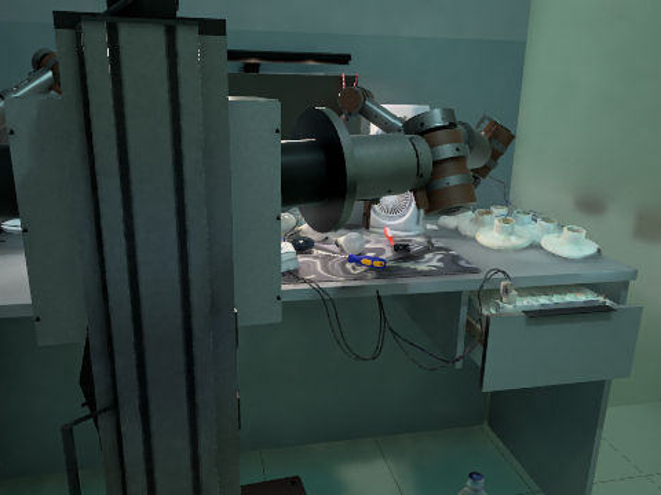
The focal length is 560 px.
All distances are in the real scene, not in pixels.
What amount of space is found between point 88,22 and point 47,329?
381mm

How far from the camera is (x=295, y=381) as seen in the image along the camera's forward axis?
1747mm

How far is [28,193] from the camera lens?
1.927 ft

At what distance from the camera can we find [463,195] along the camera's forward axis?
83.5 centimetres

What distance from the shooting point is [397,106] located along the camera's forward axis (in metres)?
1.42

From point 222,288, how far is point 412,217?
98.8 cm

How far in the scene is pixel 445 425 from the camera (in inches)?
75.47

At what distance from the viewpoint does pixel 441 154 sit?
0.83m

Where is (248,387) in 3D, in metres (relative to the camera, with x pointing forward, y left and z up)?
(1.718, 0.254, -0.433)

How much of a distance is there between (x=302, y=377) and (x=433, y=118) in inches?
43.86

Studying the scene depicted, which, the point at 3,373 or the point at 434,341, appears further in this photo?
the point at 3,373

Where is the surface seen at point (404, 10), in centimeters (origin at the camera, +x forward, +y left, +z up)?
(150.1, -19.9, 64.2)

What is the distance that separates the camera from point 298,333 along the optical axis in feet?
5.59

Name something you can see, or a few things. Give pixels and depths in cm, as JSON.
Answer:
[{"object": "light fixture", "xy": [492, 238], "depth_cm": 142.0}]

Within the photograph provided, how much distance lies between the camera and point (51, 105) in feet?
1.87

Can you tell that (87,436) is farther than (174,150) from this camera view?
Yes

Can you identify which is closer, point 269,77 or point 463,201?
point 463,201

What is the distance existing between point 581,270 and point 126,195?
108.6 cm
